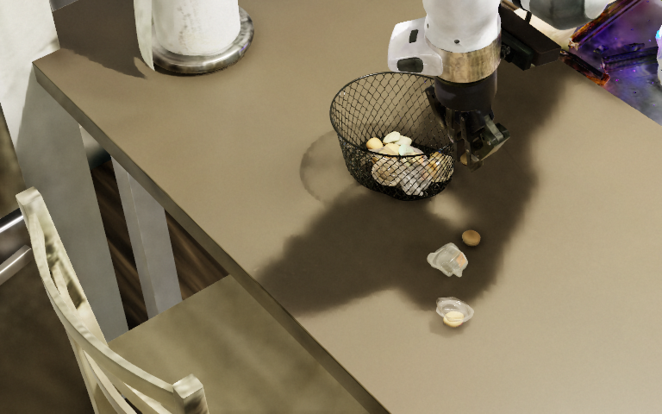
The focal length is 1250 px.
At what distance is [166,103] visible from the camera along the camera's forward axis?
6.367ft

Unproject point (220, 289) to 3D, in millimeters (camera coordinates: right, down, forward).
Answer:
(-182, 135, 2057)

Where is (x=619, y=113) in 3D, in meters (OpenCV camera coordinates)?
(0.431, -0.140, 1.876)

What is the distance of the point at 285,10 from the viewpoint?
209.7 centimetres

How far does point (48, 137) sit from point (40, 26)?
0.725 feet

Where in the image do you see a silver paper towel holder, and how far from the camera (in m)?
(231, 54), 1.982 m

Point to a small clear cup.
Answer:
(448, 311)

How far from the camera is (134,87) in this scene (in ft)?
6.472

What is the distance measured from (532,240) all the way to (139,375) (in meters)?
0.557

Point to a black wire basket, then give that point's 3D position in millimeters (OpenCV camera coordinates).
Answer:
[365,182], at (48, -35, 1773)

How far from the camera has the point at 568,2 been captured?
4.457 feet

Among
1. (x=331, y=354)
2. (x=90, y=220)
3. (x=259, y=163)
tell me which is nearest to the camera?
(x=331, y=354)

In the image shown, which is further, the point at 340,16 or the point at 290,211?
the point at 340,16

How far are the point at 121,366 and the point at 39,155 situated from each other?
0.700 m

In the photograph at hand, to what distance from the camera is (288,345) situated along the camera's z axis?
6.453 feet

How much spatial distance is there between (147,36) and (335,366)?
64.8 cm

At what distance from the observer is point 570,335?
5.193 feet

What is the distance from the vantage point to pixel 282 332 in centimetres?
198.6

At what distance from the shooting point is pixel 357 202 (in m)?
1.769

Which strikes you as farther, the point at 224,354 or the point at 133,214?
the point at 133,214
